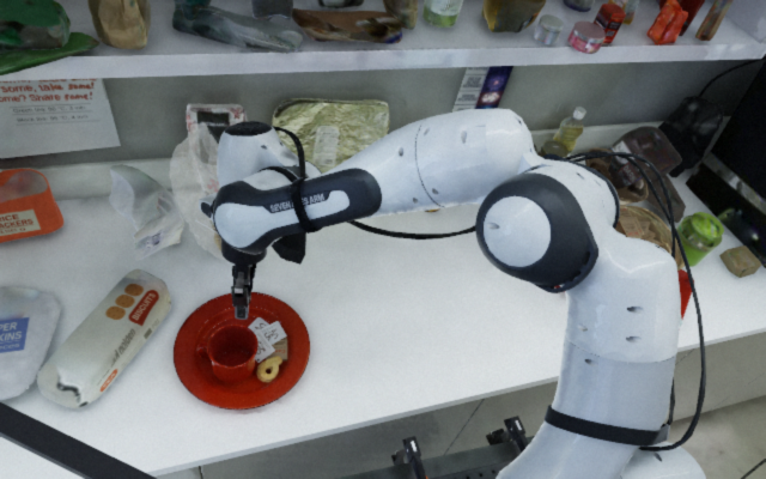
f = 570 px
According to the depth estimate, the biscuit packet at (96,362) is 987 mm from the camera.
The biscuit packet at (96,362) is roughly 111 mm across.
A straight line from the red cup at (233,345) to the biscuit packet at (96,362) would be 243 mm long.
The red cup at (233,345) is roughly 97 mm across.
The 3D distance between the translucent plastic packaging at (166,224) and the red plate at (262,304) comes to 252 mm.
